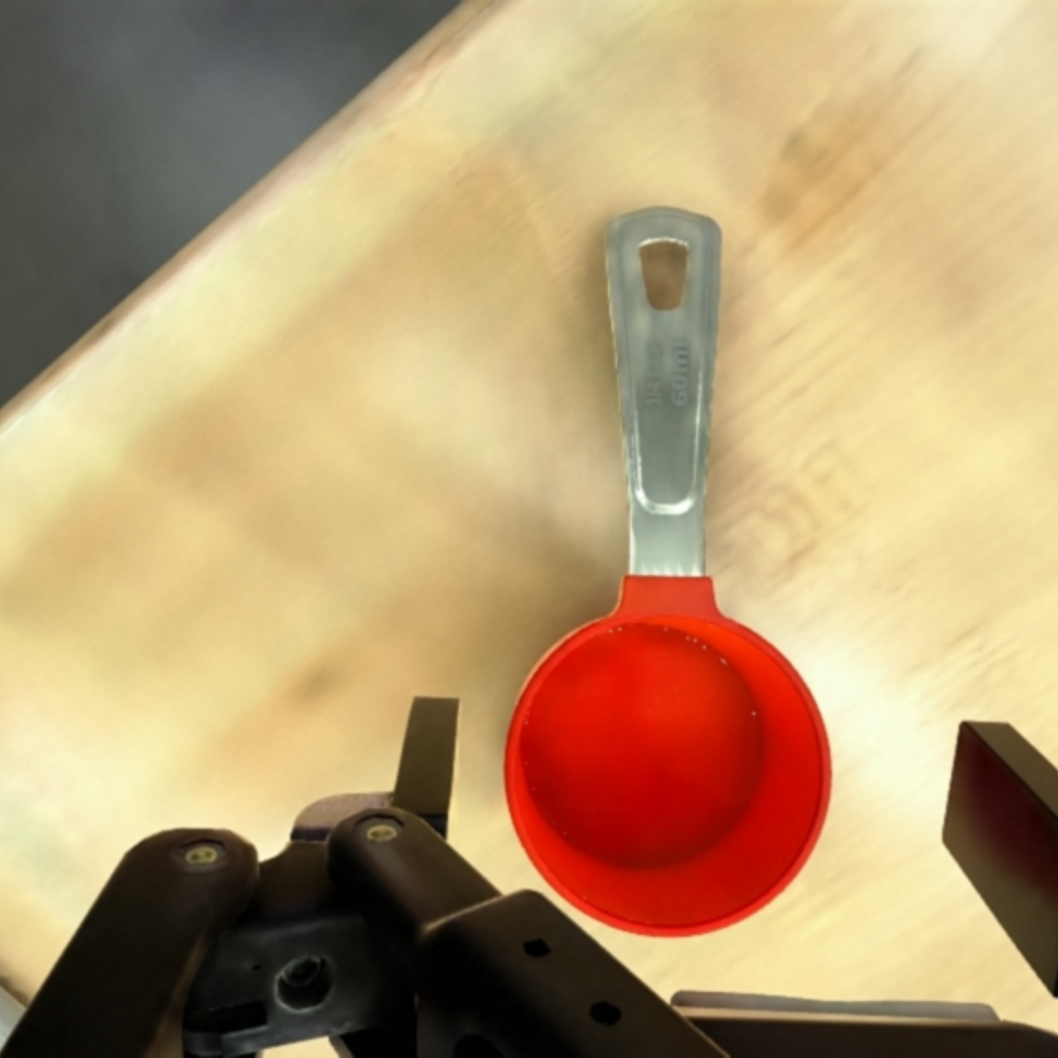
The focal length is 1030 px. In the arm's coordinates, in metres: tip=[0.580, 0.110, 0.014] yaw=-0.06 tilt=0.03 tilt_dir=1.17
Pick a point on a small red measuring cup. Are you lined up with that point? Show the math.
Small red measuring cup: pixel (676, 781)
Where the gripper would land: (664, 677)
Offset right in the image ≈ 0.003 m
Offset up in the image ≈ -0.019 m
Image right, in the arm's axes = (cos(yaw), sin(yaw)) = (cos(-0.06), sin(-0.06)) = (0.998, -0.060)
Image up, in the arm's axes = (-sin(yaw), cos(yaw)) = (0.060, 0.998)
Move = offset right × image right + offset up × image up = 0.003 × (0.998, -0.060) + (-0.019) × (0.060, 0.998) = (0.002, -0.019) m
New position = tip + move = (0.580, 0.110) + (0.002, -0.019) = (0.582, 0.091) m
Length of the move = √(0.002² + (-0.019)²) = 0.019 m
Lined up (within 0.02 m)? 0.019 < 0.02, so yes
